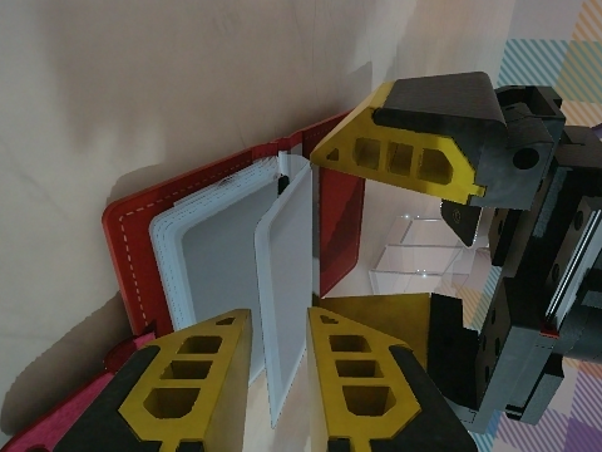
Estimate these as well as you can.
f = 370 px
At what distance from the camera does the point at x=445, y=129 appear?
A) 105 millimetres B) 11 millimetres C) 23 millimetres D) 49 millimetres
A
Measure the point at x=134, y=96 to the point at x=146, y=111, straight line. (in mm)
5 millimetres
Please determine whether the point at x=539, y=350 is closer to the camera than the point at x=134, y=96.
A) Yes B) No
B
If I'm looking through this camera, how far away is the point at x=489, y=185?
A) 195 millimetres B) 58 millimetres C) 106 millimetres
C
